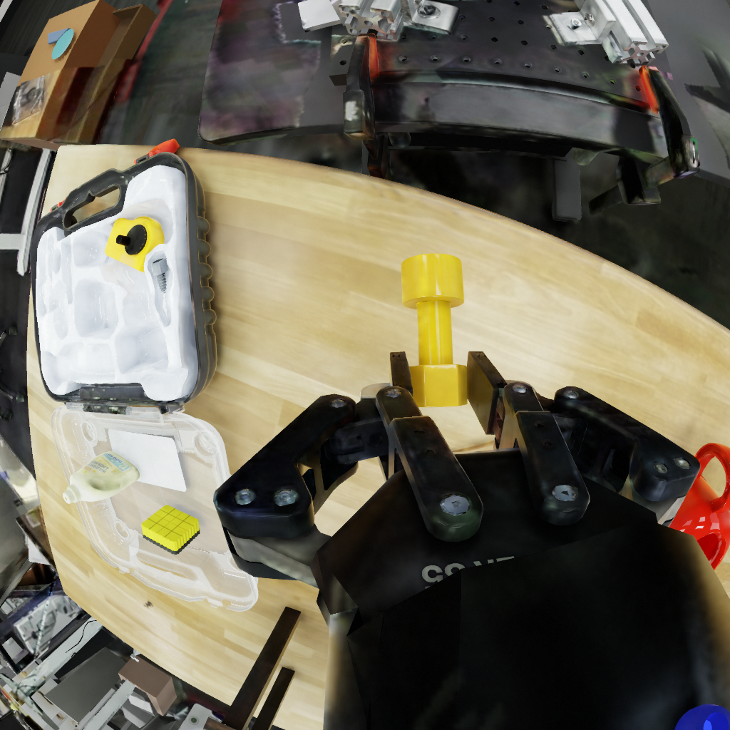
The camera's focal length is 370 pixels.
Prompt: TCP to the yellow block at pixel (172, 525), side/vertical/depth components? I need it in inches. No need to be exact.
Response: Left: 10 in, down: 9 in and forward: 3 in.

Prompt: TCP to the pale yellow bottle, side/vertical/depth components? I need it in inches. No need to be exact.
Response: Left: 13 in, down: 7 in and forward: 3 in.

